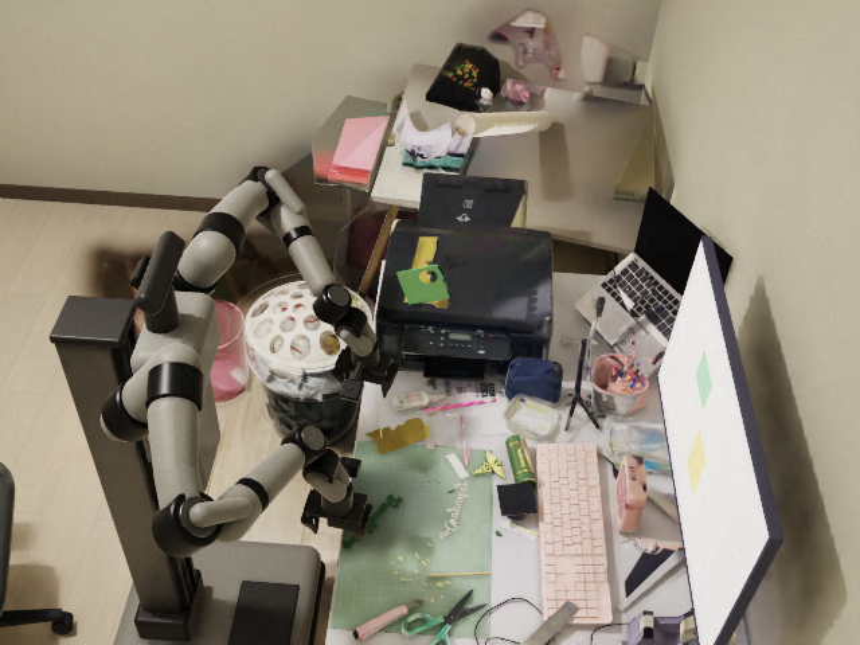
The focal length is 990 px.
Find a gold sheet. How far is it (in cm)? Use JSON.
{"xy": [406, 433], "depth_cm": 222.3}
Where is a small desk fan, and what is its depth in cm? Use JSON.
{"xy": [630, 480], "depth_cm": 198.5}
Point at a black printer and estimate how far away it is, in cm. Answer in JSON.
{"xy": [481, 270], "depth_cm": 233.1}
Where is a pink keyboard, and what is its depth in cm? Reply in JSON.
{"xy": [570, 522], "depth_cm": 204.4}
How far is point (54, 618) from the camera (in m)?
2.59
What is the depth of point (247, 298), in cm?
359.6
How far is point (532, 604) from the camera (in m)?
1.93
